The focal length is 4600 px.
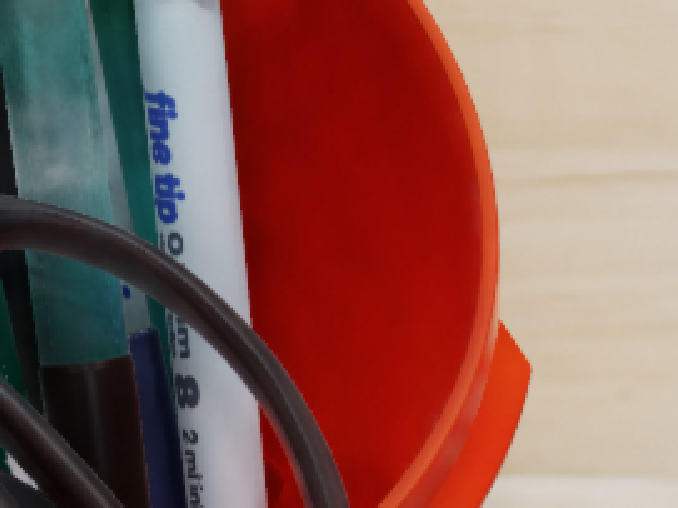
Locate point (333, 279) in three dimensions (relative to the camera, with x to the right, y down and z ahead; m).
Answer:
(-0.001, 0.003, 0.563)

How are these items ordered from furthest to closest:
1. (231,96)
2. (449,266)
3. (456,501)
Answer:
1. (231,96)
2. (449,266)
3. (456,501)

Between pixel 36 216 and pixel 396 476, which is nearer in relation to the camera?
pixel 36 216

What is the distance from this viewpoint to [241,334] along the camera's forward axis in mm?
506

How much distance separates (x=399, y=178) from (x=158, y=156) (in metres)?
0.03

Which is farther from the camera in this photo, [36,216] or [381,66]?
[381,66]

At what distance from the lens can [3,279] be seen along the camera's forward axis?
1.773ft

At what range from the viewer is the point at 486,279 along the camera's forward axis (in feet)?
1.65

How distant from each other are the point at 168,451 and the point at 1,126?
4.3 centimetres

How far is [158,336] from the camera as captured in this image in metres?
0.55

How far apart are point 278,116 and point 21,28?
0.05 m

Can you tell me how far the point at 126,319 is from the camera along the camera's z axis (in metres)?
0.54

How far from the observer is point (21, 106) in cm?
52.9

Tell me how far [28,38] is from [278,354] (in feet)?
0.22

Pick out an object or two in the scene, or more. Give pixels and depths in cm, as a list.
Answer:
- marker (168, 36): 53.3 cm

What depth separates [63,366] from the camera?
0.53 meters

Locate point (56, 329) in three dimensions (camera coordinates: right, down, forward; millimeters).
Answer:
(-33, 9, 531)

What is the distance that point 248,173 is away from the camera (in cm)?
57.0
